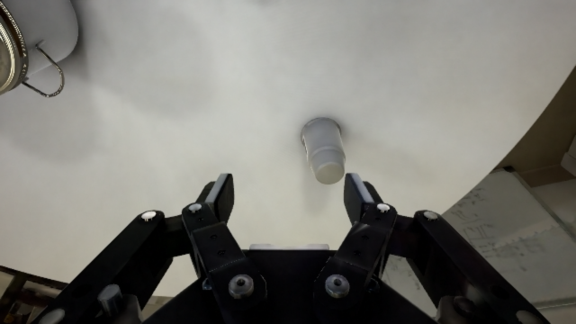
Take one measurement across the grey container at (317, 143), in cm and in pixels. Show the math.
Physical size ~ 3.8 cm
Edge pixels: (306, 156), (342, 145)
Apparent size = sqrt((342 - 306)**2 + (156 - 145)**2) = 38 px
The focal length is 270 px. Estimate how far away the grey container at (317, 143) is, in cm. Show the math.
Distance = focal length * physical size / apparent size = 270 * 3.8 / 38 = 27.0 cm
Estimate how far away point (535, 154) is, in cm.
128.4
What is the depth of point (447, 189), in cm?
37.1
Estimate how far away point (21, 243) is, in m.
0.417
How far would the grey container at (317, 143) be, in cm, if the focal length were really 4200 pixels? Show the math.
Distance = focal length * physical size / apparent size = 4200 * 3.8 / 38 = 420.0 cm
